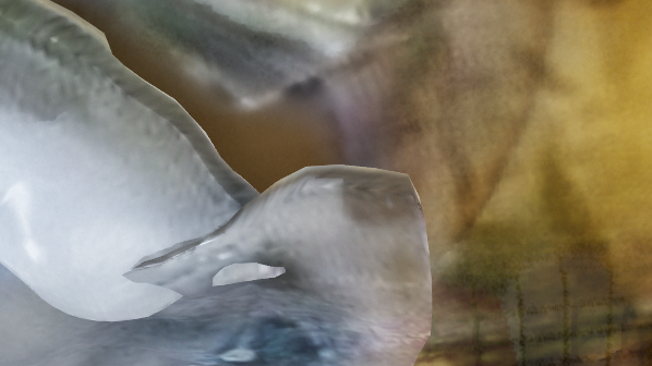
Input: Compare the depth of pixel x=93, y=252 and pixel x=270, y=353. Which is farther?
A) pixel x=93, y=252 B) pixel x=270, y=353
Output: B
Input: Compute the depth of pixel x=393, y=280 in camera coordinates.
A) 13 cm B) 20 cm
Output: A
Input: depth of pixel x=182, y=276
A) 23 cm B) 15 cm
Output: B
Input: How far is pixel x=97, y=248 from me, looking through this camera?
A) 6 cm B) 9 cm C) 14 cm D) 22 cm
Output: C
